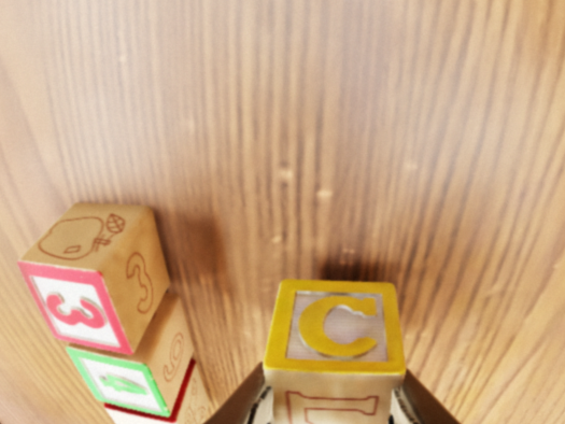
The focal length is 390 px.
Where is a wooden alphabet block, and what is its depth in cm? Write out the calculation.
Position in the image: (335, 380)
Opposite edges: (263, 358), (405, 363)
Size in pixels = √((405 − 263)² + (363 − 358)²) = 142 px
Real size ≈ 2.9 cm
Distance = focal length × real size / size in pixels = 390 × 2.9 / 142 = 8.0 cm
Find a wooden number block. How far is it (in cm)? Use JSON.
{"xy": [84, 278], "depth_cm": 7.8}
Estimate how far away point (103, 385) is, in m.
0.104
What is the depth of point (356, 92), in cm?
8.5
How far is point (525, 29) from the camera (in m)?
0.074
